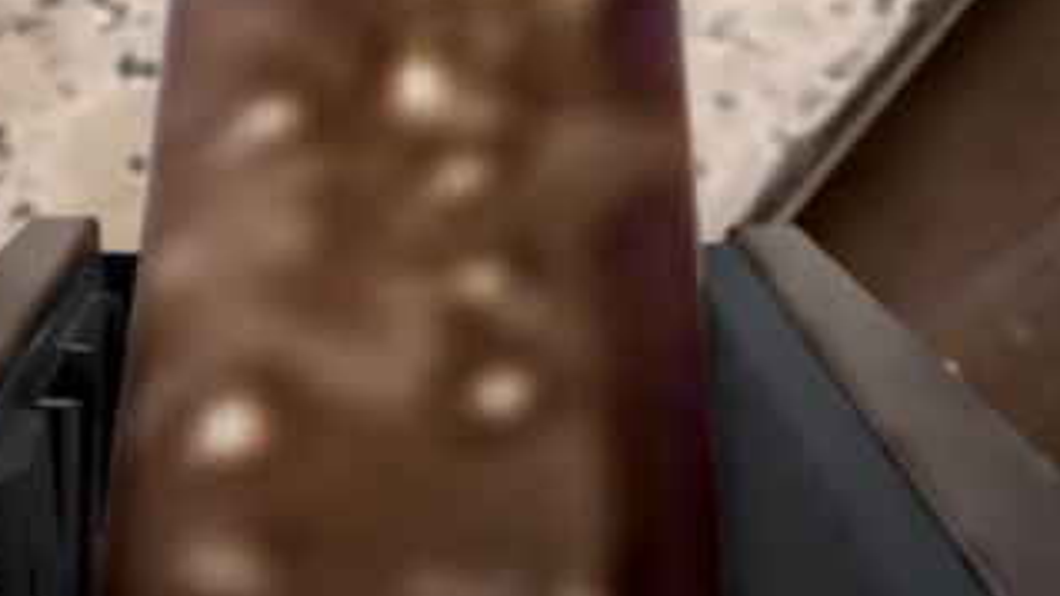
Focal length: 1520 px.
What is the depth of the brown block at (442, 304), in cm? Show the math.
Actual span ≈ 2.8 cm
Edge pixels: (134, 290), (702, 317)
Apparent span = √((702 − 134)² + (317 − 290)²) = 569 px
Distance from the camera = focal length × actual span / apparent span = 1520 × 2.8 / 569 = 7.5 cm
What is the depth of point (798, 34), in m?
0.157
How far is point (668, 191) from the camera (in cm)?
7.7
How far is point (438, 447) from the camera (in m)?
0.070
